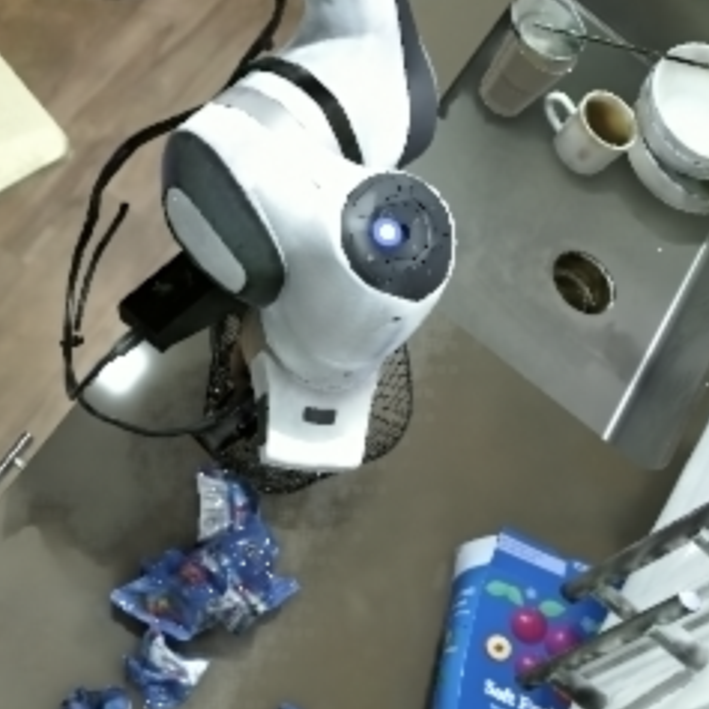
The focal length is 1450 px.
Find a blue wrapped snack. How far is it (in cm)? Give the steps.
Location: (234, 563)
Edges: (218, 538), (264, 609)
Size in pixels = √((264 − 218)² + (609 − 538)²) = 85 px
Actual size ≈ 6.8 cm
Depth = focal length × actual size / size in pixels = 1450 × 6.8 / 85 = 116.0 cm
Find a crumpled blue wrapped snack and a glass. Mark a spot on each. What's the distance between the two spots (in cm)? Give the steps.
Crumpled blue wrapped snack: at (175, 686), depth ≈ 110.2 cm
Glass: at (510, 79), depth ≈ 169.0 cm
Gap across the image ≈ 74.2 cm
Depth gap = 169.0 − 110.2 = 58.8 cm
Total distance = √(gap across the image² + depth gap²) = √(74.2² + 58.8²) = 94.7 cm
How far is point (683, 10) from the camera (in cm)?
181.2
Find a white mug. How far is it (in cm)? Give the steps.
Location: (593, 139)
Edges: (556, 133), (637, 133)
Size in pixels = 637 − 556 = 81 px
Actual size ≈ 9.7 cm
Depth = focal length × actual size / size in pixels = 1450 × 9.7 / 81 = 173.6 cm
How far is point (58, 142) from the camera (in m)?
1.33
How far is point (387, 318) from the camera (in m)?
0.79
